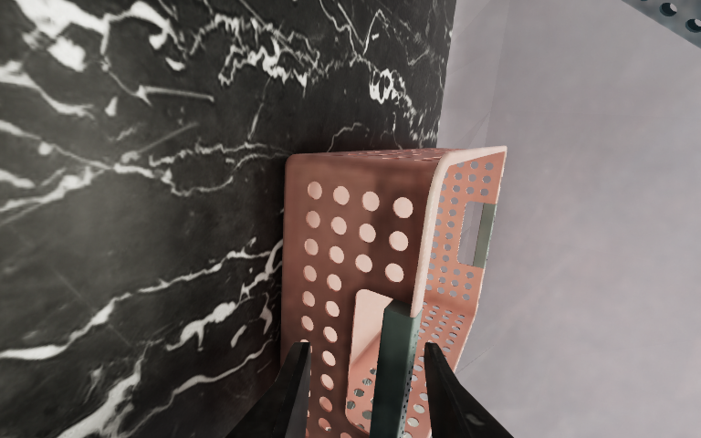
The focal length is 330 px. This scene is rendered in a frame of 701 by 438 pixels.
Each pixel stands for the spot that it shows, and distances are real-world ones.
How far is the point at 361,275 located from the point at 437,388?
0.056 meters

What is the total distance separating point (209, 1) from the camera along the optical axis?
0.397 ft

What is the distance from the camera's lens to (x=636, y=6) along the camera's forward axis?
0.637ft

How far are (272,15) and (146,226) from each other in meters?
0.104

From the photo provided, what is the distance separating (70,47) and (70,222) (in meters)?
0.048

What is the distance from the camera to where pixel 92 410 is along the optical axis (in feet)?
0.367

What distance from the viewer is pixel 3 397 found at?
0.091m

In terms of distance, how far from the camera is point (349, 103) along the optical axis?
218 millimetres

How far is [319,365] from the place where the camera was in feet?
0.597

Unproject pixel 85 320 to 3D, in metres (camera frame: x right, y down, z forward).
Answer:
(-0.083, 0.032, 0.105)

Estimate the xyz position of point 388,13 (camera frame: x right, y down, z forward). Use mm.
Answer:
(27, -149, 243)

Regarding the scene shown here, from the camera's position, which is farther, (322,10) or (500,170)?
(500,170)

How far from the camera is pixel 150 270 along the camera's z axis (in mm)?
120

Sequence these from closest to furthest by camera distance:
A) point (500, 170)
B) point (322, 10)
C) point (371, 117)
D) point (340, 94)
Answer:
point (322, 10), point (340, 94), point (371, 117), point (500, 170)

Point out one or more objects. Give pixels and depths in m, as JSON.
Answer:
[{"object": "pink basket", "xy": [376, 291], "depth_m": 0.153}]

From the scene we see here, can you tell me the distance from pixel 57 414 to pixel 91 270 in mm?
45

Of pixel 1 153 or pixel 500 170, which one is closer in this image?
pixel 1 153

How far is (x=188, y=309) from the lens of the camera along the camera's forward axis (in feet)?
0.454
